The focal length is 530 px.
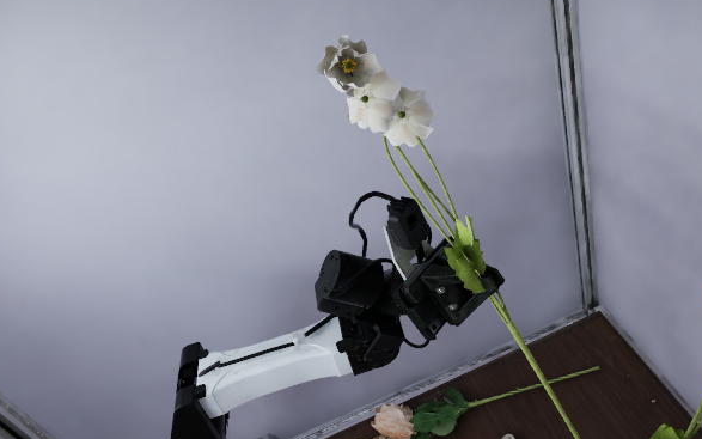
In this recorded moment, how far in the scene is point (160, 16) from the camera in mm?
664

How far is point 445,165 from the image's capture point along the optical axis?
88.2 centimetres

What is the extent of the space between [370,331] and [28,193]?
0.490 metres

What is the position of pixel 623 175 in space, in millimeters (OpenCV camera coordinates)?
(439, -70, 812)

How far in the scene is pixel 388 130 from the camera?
0.483m

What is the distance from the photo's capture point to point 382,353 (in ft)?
2.194

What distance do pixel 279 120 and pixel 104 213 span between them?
0.910 ft

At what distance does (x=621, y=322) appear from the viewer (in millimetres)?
1069

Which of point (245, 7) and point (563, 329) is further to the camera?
point (563, 329)

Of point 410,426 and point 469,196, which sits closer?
point 469,196

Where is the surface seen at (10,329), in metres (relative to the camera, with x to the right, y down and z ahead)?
(-0.500, 0.158, 0.878)

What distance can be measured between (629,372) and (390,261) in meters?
0.639

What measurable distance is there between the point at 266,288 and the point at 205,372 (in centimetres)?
27.3

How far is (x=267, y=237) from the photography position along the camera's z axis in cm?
88.6

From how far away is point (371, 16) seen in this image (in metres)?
0.714

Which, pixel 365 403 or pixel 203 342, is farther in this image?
pixel 365 403

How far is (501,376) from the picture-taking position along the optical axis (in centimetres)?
106.8
